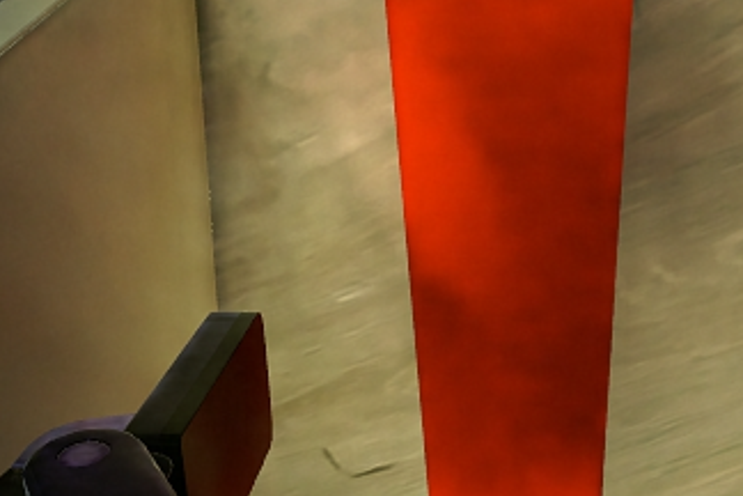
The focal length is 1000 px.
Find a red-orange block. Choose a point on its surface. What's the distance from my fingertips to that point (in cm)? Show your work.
Where the fingertips would meet: at (515, 351), depth: about 15.6 cm
Red-orange block: at (535, 276), depth: about 21.8 cm
Ahead = object depth - fingertip depth = 21.8 - 15.6 = 6.2 cm
Right of the fingertips: about 0.5 cm
Down from the fingertips: about -1.2 cm
Straight-line distance = sqrt(ahead^2 + right^2 + down^2) = sqrt(6.2^2 + 0.5^2 + (-1.2)^2) = 6.3 cm
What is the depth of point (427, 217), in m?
0.209
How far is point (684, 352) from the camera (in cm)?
49.9
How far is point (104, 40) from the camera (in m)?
0.307
